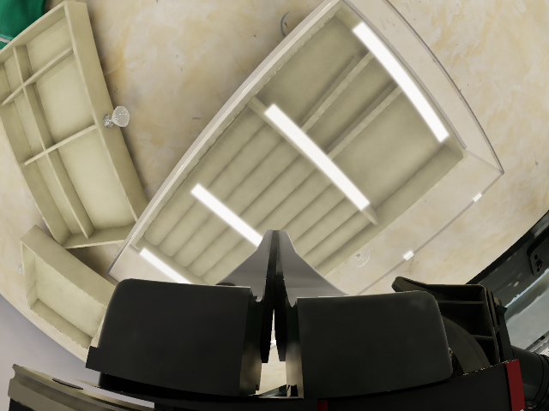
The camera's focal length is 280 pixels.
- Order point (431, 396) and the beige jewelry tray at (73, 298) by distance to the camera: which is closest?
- Point (431, 396)
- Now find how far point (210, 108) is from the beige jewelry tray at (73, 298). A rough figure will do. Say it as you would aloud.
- Thirteen inches
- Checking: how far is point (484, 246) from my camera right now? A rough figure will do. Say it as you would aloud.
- Eleven inches
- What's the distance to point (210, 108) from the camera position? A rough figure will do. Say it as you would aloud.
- Nine inches
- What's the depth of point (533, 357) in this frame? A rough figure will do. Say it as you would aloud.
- Five inches
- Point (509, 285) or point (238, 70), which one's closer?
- Point (238, 70)
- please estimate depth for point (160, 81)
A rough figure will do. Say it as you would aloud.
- Eight inches
